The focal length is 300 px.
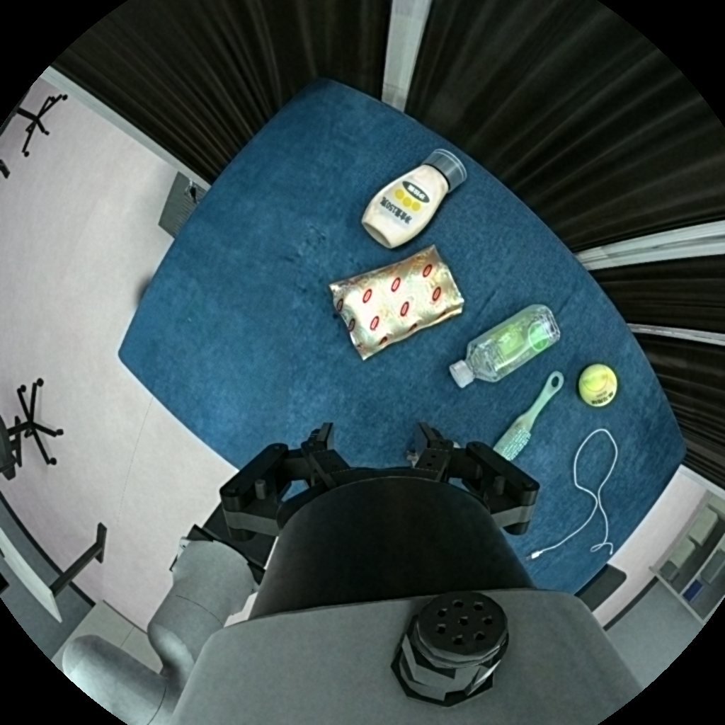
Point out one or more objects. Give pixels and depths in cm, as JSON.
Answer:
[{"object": "brush", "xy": [520, 432], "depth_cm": 38.4}, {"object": "tennis ball", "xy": [602, 392], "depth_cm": 33.3}, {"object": "clear bottle", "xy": [541, 332], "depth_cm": 32.7}, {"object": "cream sauce bottle", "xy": [424, 195], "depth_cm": 31.2}]

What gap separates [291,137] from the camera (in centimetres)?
34.2

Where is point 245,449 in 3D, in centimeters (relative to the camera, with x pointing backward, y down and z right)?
(-41.1, 13.0, -17.6)

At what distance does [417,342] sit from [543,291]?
209 mm

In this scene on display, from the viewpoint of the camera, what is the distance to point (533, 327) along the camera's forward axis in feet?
1.071

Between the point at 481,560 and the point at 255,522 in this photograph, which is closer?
the point at 481,560

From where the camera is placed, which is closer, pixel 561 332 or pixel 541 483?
pixel 561 332

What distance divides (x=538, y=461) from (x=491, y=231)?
0.365 meters

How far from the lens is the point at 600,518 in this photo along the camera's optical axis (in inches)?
17.19

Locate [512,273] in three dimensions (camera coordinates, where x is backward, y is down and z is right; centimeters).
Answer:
(-37.0, -12.5, 21.1)

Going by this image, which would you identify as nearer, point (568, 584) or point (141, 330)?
point (141, 330)

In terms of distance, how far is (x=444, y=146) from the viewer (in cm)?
34.2

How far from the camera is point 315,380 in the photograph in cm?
39.4

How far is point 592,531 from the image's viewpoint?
0.442m

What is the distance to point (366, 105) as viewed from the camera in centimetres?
33.2

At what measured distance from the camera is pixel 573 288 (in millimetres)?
371

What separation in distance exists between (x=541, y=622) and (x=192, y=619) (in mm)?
507

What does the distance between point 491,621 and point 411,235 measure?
0.367 m
